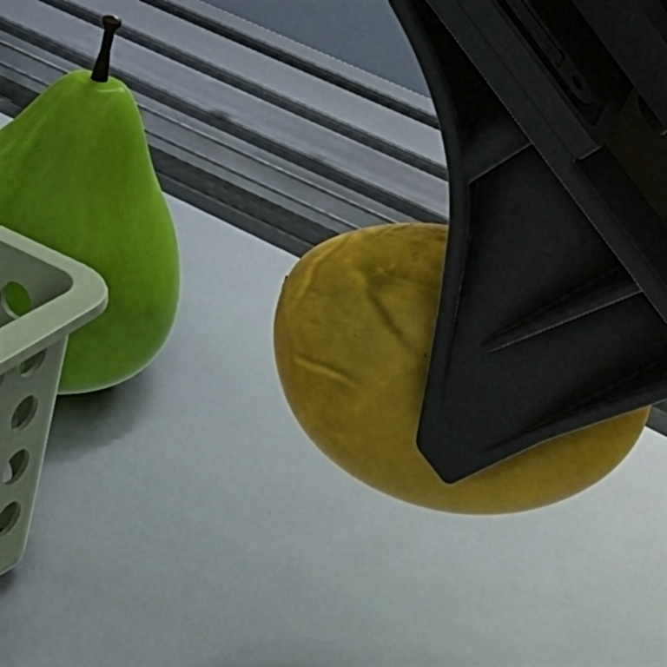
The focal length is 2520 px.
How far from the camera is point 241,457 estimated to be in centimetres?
68.5

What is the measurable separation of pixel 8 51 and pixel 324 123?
114mm

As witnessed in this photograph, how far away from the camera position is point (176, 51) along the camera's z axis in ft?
2.91

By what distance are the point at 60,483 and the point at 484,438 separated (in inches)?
6.47

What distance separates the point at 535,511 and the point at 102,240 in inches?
5.40

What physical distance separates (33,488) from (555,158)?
186 millimetres

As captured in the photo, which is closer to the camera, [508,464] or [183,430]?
[508,464]

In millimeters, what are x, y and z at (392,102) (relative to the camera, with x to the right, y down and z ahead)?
(20, -80, 875)

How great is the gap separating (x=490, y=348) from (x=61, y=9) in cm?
43.1

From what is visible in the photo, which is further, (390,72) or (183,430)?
(390,72)

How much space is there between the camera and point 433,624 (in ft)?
2.07

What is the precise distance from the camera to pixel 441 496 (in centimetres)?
55.4

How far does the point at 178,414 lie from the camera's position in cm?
69.9

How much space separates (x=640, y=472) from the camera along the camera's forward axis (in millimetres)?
704

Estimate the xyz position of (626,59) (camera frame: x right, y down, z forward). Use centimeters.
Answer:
(5.6, -5.3, 48.5)

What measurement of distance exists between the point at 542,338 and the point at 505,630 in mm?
134

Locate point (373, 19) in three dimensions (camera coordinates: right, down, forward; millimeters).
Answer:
(16, -126, 1008)

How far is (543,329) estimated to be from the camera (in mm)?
512

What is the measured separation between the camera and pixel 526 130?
1.572ft

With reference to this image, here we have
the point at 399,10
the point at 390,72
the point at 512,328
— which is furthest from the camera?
the point at 390,72

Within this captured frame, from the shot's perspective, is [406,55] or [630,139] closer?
[630,139]

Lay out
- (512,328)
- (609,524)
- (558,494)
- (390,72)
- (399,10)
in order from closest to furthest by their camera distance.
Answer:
(399,10) → (512,328) → (558,494) → (609,524) → (390,72)

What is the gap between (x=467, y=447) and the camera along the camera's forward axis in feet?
1.77
